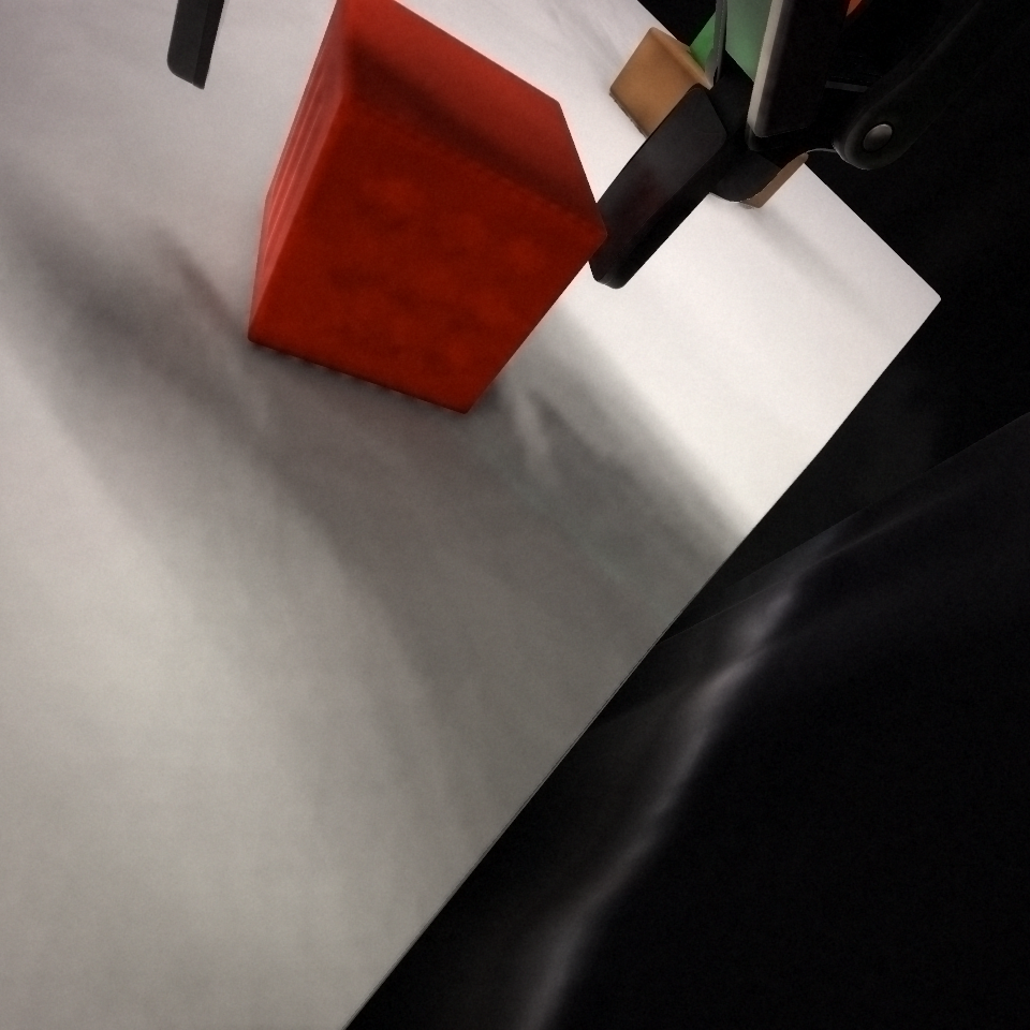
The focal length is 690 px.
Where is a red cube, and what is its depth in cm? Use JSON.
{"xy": [485, 222], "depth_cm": 12.6}
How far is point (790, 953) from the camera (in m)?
0.12
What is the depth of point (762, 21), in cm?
11.3
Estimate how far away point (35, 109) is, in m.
0.15
